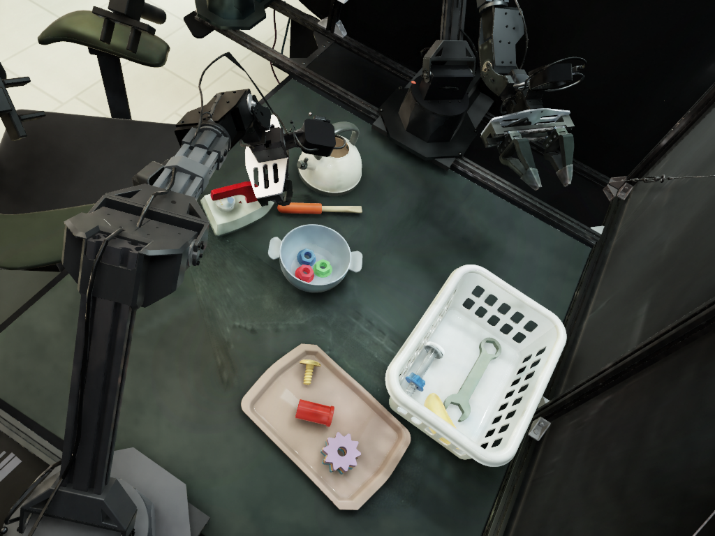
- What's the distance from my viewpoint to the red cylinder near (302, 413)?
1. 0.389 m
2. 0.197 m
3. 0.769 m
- 3.
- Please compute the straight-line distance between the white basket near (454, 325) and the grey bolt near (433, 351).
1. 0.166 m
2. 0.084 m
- 2.
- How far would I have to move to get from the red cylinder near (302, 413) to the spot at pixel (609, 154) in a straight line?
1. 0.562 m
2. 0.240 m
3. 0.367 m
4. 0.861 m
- 4.
